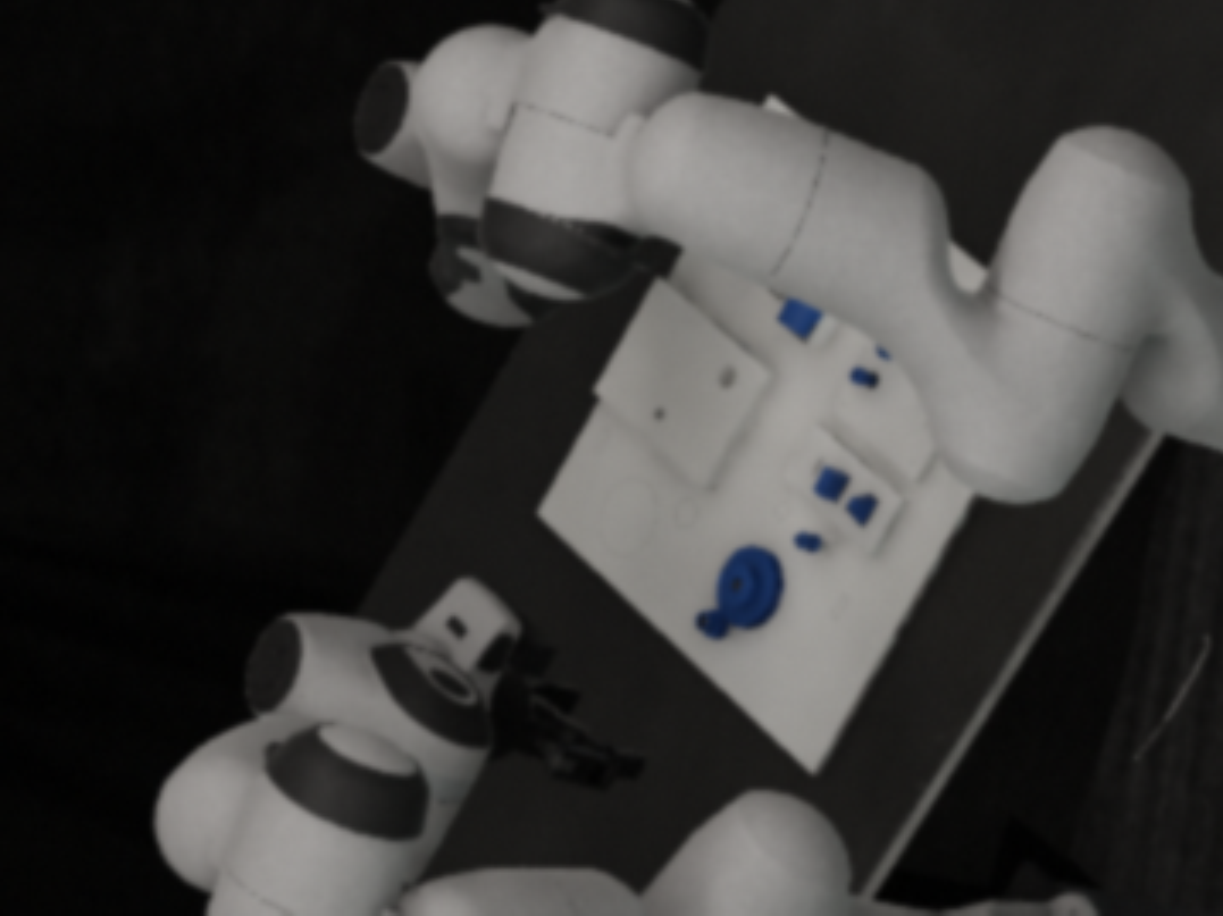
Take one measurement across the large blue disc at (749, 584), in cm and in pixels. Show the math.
Real span ≈ 6.4 cm
Opposite edges: (749, 545), (749, 629)
Apparent span = 629 - 545 = 84 px
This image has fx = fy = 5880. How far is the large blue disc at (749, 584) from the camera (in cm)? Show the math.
Depth = focal length * real span / apparent span = 5880 * 6.4 / 84 = 448.0 cm
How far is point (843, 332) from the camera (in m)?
4.441
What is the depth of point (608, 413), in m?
4.586
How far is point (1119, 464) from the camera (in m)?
4.245
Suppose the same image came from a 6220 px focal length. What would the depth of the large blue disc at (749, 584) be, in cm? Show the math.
Depth = focal length * real span / apparent span = 6220 * 6.4 / 84 = 473.9 cm
